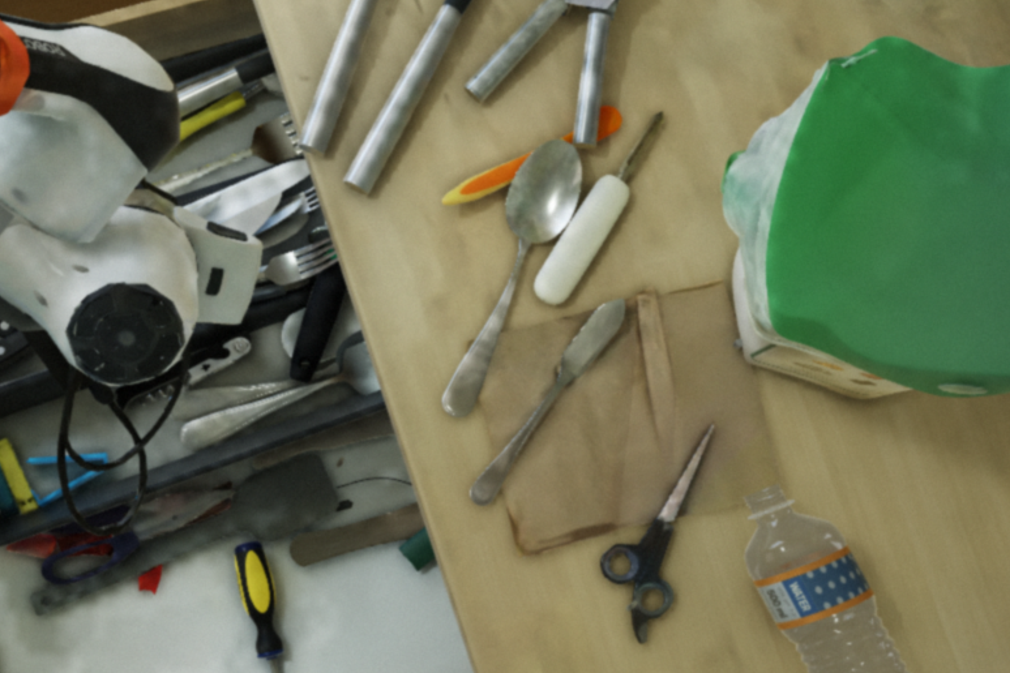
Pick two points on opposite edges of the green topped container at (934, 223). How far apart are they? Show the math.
Real size ≈ 21.8 cm
Opposite edges: (945, 58), (949, 396)
Size in pixels = √((949 - 945)² + (396 - 58)²) = 338 px
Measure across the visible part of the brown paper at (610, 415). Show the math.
Real size ≈ 18.1 cm
Opposite edges: (528, 436), (755, 380)
Size in pixels = √((755 - 528)² + (436 - 380)²) = 234 px
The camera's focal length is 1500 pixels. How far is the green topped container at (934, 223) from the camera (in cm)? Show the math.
Distance = focal length × real size / size in pixels = 1500 × 21.8 / 338 = 96.7 cm
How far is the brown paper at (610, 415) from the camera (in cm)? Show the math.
Distance = focal length × real size / size in pixels = 1500 × 18.1 / 234 = 116.0 cm
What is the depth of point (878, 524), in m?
1.15
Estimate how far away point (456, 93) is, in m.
1.16
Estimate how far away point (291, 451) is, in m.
1.27
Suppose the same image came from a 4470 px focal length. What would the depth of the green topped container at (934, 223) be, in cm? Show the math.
Distance = focal length × real size / size in pixels = 4470 × 21.8 / 338 = 288.3 cm
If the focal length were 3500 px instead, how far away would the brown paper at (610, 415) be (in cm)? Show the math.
Distance = focal length × real size / size in pixels = 3500 × 18.1 / 234 = 270.7 cm
